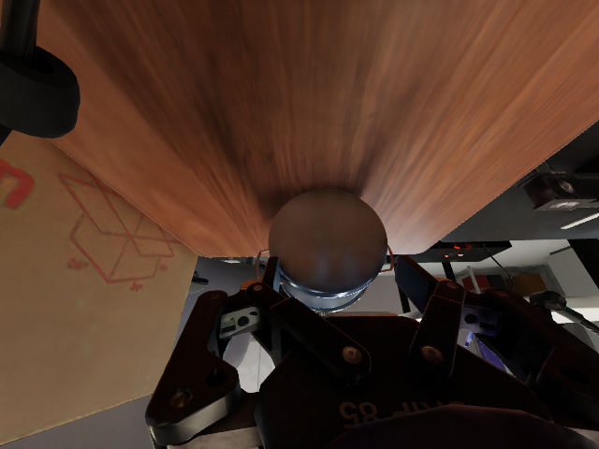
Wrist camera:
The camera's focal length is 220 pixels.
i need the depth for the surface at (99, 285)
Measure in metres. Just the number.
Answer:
0.187
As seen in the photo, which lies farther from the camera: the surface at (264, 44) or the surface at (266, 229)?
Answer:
surface at (266, 229)
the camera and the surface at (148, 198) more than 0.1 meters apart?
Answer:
Yes.
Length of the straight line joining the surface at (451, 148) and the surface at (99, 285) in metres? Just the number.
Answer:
0.300
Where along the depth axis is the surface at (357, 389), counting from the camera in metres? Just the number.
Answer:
0.064
